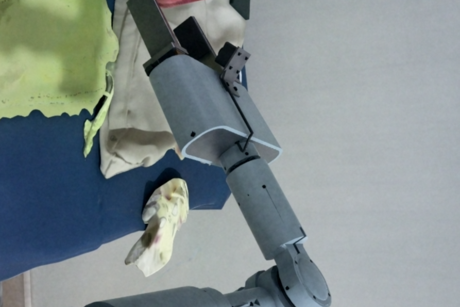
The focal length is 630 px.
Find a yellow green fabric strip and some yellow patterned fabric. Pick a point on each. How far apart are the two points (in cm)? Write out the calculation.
Yellow green fabric strip: at (88, 130), depth: about 78.7 cm
Yellow patterned fabric: at (163, 209), depth: about 85.8 cm
Difference in the image plane: about 14.5 cm
Depth difference = 85.8 - 78.7 = 7.1 cm
Distance = sqrt(difference in the image plane^2 + depth difference^2) = sqrt(14.5^2 + 7.1^2) = 16.1 cm
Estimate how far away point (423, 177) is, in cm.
112.6
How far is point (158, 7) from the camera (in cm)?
63.2
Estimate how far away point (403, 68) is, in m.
1.154
